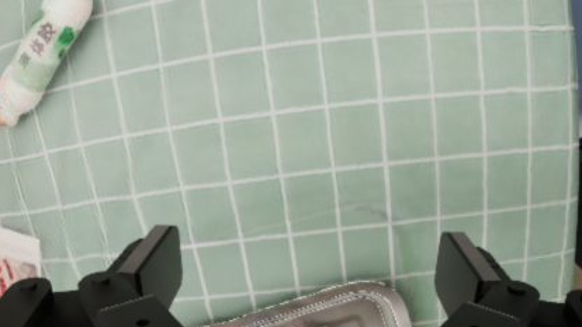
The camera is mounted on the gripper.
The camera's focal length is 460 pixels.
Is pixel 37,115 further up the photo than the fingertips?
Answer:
yes
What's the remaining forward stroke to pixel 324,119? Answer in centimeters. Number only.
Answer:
19
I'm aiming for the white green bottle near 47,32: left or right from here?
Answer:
left
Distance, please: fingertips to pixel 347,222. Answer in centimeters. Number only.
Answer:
20
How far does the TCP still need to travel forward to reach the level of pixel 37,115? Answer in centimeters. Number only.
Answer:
18
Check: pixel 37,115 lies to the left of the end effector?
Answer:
yes
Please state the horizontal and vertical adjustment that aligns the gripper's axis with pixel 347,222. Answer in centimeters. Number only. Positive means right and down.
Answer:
(3, 6)
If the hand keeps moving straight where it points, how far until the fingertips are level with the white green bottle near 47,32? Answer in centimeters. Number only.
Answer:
16
